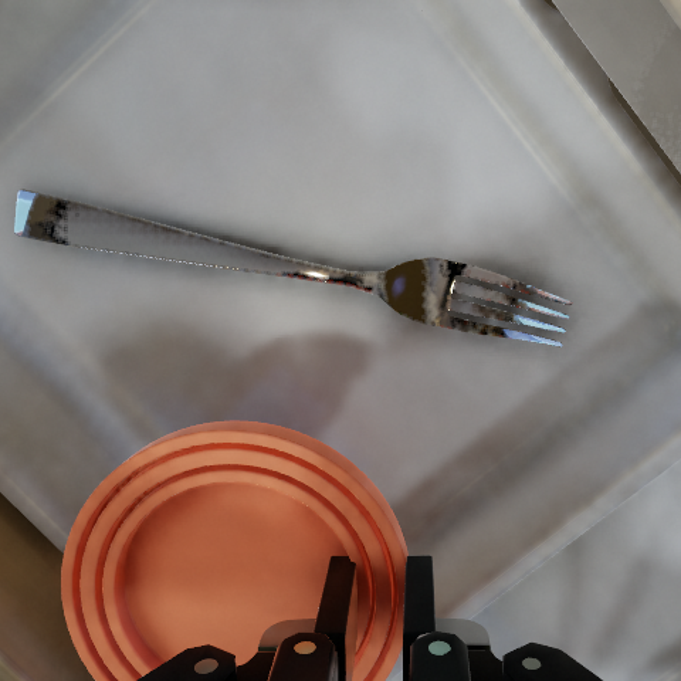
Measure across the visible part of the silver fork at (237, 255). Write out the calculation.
True span ≈ 20.2 cm
Opposite edges: (15, 215), (568, 316)
Span in the image = √((568 − 15)² + (316 − 215)²) = 562 px
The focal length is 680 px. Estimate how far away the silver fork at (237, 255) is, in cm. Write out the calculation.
Distance = focal length × true span / span in the image = 680 × 20.2 / 562 = 24.4 cm
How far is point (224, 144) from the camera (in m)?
0.24
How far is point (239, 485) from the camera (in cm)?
17.9
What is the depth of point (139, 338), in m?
0.26
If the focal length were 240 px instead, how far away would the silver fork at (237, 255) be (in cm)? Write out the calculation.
Distance = focal length × true span / span in the image = 240 × 20.2 / 562 = 8.6 cm
